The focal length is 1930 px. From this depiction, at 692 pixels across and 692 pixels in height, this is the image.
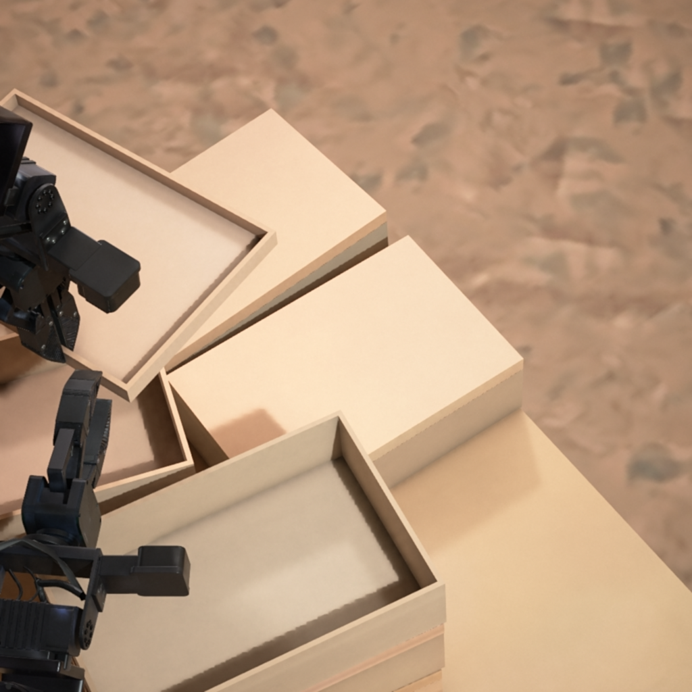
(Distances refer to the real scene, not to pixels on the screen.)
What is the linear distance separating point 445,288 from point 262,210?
0.26 metres

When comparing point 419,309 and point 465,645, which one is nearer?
point 465,645

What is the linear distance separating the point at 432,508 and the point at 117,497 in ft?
1.36

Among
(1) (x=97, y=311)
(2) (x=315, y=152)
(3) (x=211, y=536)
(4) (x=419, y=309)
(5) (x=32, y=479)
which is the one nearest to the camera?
(5) (x=32, y=479)

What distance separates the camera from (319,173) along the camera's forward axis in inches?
96.36

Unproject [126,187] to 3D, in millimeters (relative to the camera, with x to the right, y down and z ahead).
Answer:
(-228, -164, 1995)

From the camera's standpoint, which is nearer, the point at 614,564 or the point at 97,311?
the point at 97,311

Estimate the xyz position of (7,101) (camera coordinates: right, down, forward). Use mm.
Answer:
(-361, -260, 2054)

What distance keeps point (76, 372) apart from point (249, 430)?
44.3 centimetres

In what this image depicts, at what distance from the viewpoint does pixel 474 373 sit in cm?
225.7

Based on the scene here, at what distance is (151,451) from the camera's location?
214.3 centimetres

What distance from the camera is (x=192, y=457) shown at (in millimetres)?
2334

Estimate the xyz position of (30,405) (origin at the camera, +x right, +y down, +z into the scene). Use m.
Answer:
(-0.359, 0.068, 2.188)

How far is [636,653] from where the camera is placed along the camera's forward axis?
215.0cm

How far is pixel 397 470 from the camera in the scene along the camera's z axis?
227.0 centimetres

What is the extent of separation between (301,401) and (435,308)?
0.672 ft

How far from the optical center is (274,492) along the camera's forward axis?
2.06 meters

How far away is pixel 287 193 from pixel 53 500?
79.3 cm

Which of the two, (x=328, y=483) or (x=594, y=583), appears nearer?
(x=328, y=483)

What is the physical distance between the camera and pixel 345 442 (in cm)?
203.5

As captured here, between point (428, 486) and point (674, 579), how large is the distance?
0.31 metres

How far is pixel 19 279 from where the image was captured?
5.618 ft

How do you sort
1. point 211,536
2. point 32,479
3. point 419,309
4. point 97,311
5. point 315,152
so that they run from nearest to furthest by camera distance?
point 32,479 < point 97,311 < point 211,536 < point 419,309 < point 315,152
